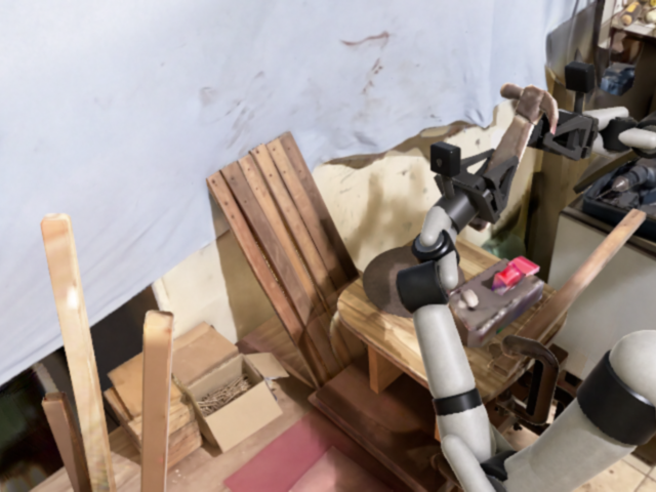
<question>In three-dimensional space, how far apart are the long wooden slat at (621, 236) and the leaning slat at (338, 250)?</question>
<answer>Approximately 0.52 m.</answer>
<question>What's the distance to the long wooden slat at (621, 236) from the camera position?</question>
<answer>It's 1.22 m away.</answer>
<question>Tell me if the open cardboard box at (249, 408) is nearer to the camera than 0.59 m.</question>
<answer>Nope.</answer>
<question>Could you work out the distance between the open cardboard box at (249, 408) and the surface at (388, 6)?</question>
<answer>About 0.75 m apart.</answer>
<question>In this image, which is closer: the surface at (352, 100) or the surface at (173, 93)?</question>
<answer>The surface at (173, 93), by the look of it.</answer>
